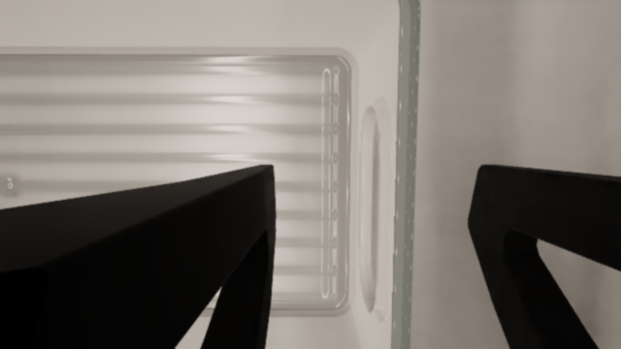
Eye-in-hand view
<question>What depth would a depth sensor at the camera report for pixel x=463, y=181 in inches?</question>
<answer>5.6 in</answer>
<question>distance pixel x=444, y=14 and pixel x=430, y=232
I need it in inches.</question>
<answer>3.0 in</answer>
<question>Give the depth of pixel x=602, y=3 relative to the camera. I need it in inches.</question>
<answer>5.3 in</answer>
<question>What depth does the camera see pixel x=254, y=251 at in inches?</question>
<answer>2.7 in</answer>
